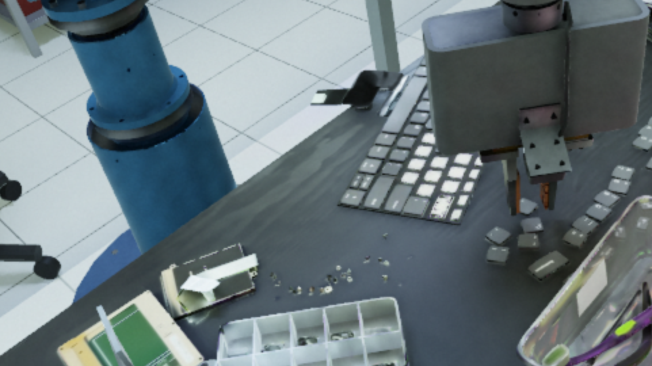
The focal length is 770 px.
Is the rectangular electronic module at [225, 266] more than 3.8 cm wide, edge to edge?
Answer:
Yes
